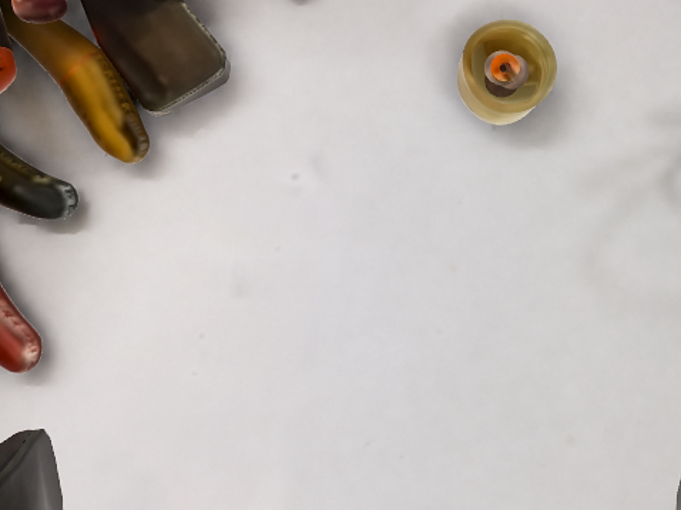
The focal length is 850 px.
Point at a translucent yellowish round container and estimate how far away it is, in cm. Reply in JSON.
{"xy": [539, 53], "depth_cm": 27.7}
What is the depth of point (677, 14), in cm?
29.4
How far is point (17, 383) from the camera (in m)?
0.274
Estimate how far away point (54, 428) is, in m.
0.273
